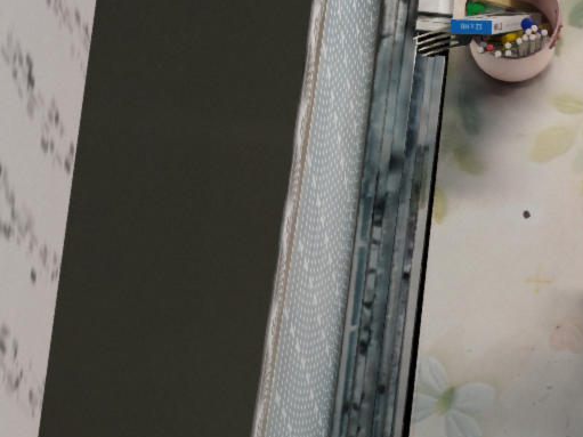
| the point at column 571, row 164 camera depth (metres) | 3.74 |
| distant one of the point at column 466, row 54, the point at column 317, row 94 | point at column 466, row 54 |
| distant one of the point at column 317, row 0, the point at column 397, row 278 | point at column 397, row 278 |
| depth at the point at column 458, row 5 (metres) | 3.78 |
